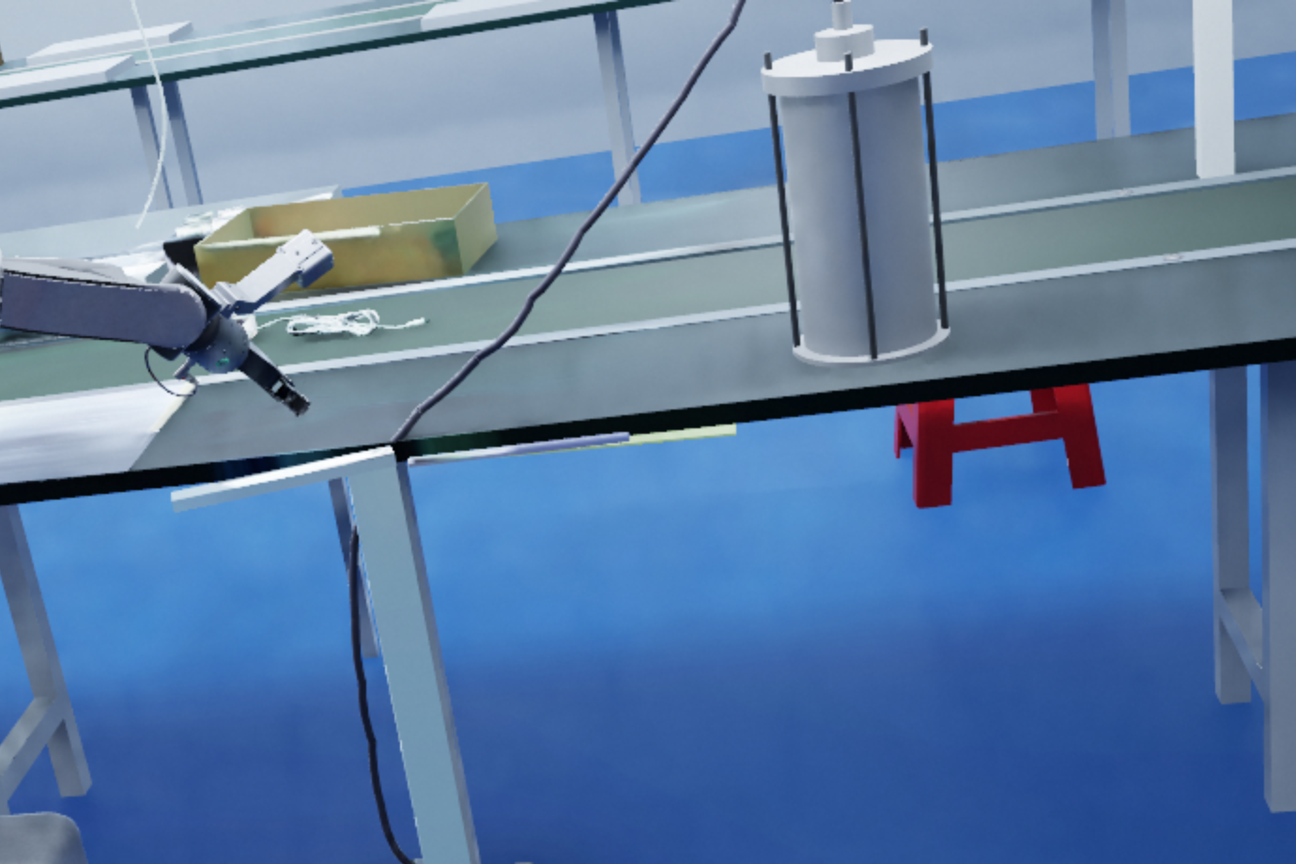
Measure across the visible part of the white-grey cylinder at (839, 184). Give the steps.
True size ≈ 16.6 cm
Opposite edges: (778, 188), (936, 179)
Size in pixels = sqrt((936 - 778)^2 + (188 - 179)^2) = 158 px
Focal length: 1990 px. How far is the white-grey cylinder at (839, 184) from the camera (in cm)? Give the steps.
Depth = focal length * true size / size in pixels = 1990 * 16.6 / 158 = 209.1 cm
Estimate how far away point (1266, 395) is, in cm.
233.7
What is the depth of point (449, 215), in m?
2.987
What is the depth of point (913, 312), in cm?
212.6
